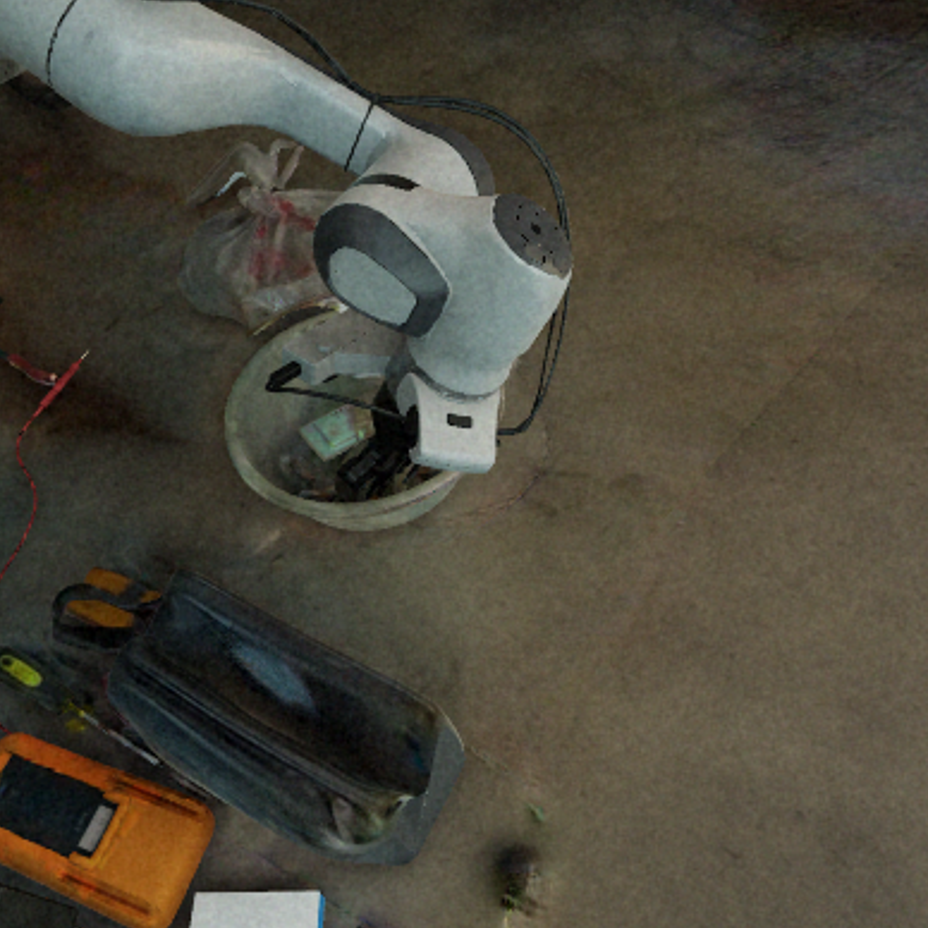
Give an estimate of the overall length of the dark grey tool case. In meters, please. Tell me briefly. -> around 0.349 metres
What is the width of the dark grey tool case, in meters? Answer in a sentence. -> My estimate is 0.126 metres.
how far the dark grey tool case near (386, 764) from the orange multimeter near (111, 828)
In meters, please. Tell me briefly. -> Looks like 0.219 metres.
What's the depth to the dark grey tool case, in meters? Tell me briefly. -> 0.579 metres from the camera.
